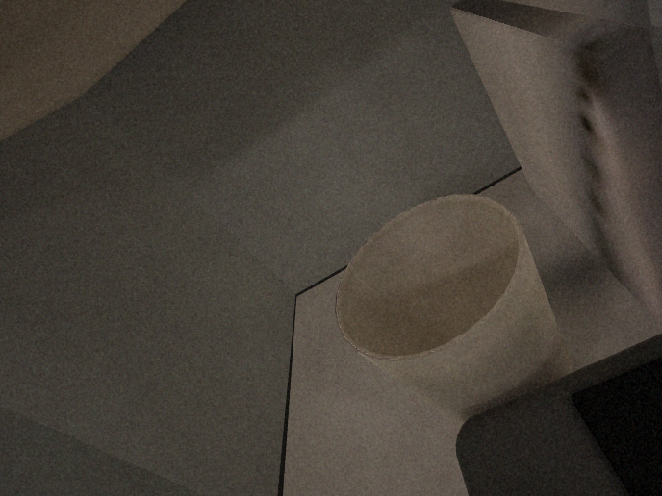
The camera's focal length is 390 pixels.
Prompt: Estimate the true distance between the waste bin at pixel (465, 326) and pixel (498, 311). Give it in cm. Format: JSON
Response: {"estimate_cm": 33.4}

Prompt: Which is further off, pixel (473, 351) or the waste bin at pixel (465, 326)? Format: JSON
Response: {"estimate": "waste bin at pixel (465, 326)"}

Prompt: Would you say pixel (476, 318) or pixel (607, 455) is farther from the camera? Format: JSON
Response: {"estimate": "pixel (476, 318)"}

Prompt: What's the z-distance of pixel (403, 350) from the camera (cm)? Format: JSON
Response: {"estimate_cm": 60.4}

